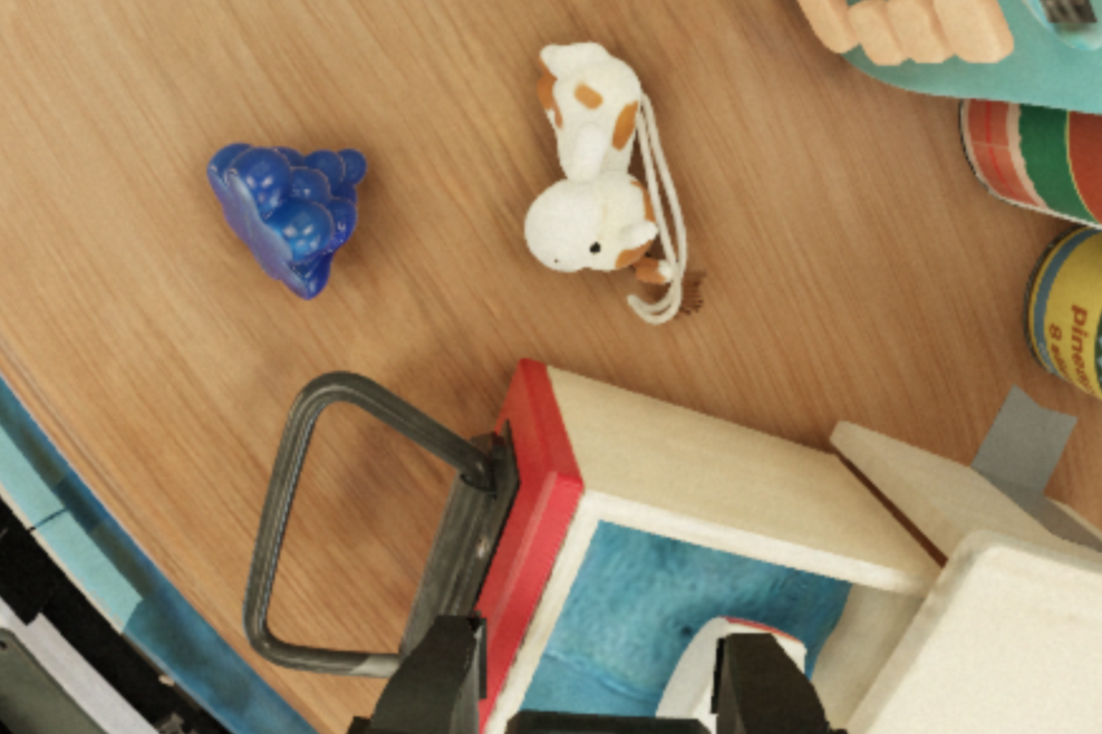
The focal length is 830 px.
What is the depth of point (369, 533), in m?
0.272
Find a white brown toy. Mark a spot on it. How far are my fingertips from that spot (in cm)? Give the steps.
Where the fingertips would meet: pixel (600, 658), depth ≈ 17.8 cm
White brown toy: pixel (596, 122), depth ≈ 21.2 cm
Ahead = object depth − fingertip depth = 21.2 − 17.8 = 3.4 cm
Right of the fingertips ≈ -0.1 cm
Down from the fingertips ≈ -13.3 cm
Total distance = √(ahead² + right² + down²) = √(3.4² + (-0.1)² + (-13.3)²) = 13.7 cm
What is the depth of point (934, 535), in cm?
21.6
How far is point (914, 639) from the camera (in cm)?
20.1
